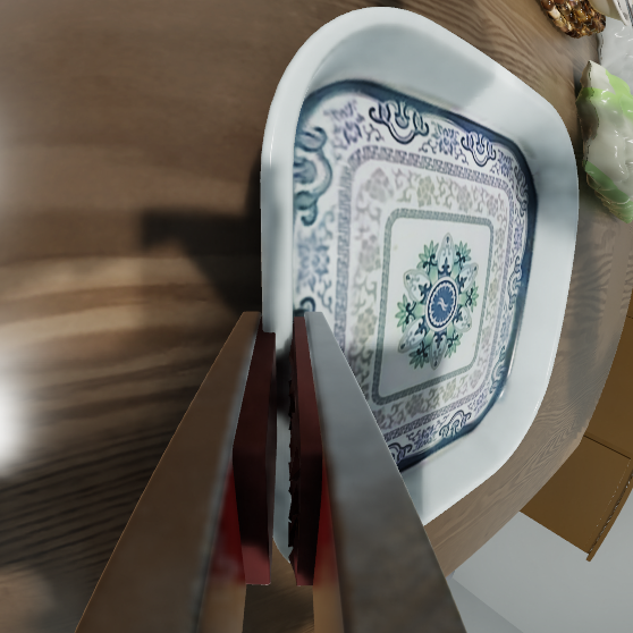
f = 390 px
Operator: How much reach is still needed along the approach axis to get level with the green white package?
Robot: 14.2 cm.
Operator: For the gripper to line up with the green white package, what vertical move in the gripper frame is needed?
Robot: Up 10.1 cm.
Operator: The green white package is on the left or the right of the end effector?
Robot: Right.
